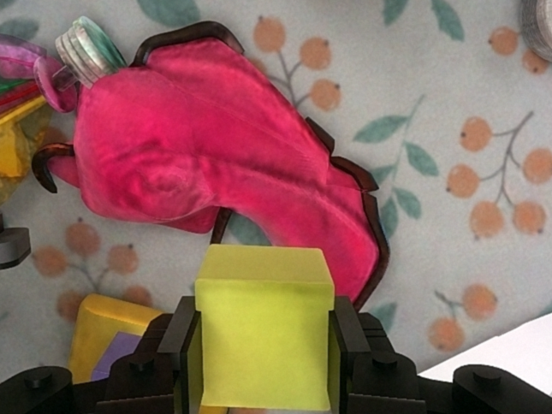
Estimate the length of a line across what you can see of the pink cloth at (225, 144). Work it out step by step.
Physical size ≈ 17.8 cm
Edges: (79, 89), (377, 201)
Apparent size = √((377 - 79)² + (201 - 89)²) = 318 px
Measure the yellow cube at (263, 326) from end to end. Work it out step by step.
Physical size ≈ 4.5 cm
Edges: (260, 407), (266, 246)
Apparent size = √((266 - 260)² + (407 - 246)²) = 161 px
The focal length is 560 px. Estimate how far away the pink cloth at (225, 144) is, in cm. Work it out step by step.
Depth = focal length × physical size / apparent size = 560 × 17.8 / 318 = 31.3 cm
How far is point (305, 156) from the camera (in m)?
0.316
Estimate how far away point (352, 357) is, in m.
0.118
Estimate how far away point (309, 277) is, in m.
0.143
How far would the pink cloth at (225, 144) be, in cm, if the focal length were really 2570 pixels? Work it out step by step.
Depth = focal length × physical size / apparent size = 2570 × 17.8 / 318 = 143.9 cm
